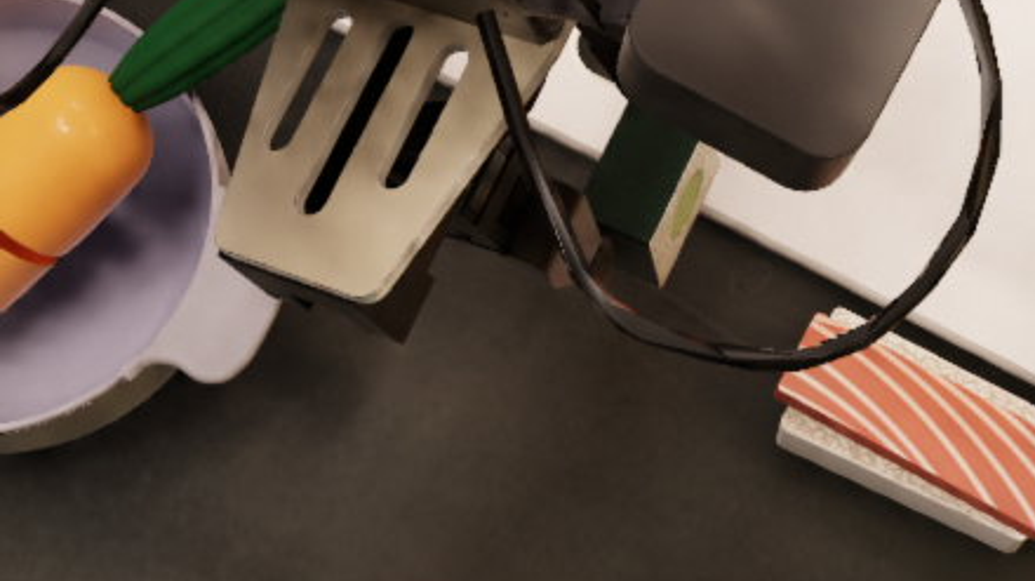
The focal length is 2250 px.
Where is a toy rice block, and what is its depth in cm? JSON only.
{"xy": [800, 429], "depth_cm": 57.7}
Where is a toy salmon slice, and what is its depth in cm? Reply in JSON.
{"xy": [1003, 469], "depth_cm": 56.6}
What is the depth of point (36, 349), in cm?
59.2
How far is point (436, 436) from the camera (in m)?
0.595
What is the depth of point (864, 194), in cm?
61.2
